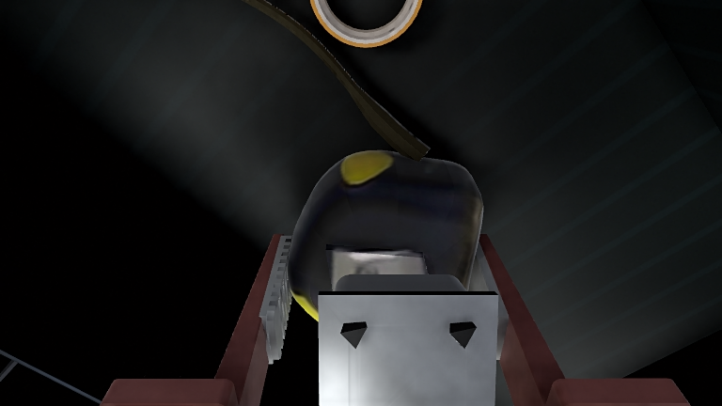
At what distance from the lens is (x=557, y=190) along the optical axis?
17.8 cm

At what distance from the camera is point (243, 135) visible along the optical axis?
168 mm

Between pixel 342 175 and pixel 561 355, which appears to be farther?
pixel 561 355

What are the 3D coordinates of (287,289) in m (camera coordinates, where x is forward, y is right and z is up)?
(0.149, -0.025, -0.029)

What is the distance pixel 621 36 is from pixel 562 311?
125 mm

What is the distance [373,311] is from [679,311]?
0.692ft

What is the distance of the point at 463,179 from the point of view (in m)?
0.143

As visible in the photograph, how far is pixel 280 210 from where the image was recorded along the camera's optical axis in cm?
18.5

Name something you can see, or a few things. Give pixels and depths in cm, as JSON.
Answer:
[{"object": "tape roll", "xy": [336, 23], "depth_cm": 13.9}]

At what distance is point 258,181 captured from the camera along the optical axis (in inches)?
7.00

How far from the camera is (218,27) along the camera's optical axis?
0.148 meters

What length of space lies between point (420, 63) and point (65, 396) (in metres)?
0.250

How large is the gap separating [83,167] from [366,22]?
0.372 ft

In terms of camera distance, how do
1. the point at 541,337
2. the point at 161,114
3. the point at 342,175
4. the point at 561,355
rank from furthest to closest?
the point at 561,355
the point at 161,114
the point at 342,175
the point at 541,337

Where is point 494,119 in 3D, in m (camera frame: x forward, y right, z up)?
(0.164, 0.049, 0.031)

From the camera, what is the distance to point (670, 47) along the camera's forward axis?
0.149m

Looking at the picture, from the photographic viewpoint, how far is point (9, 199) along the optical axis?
5.26 inches

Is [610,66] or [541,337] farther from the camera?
[610,66]
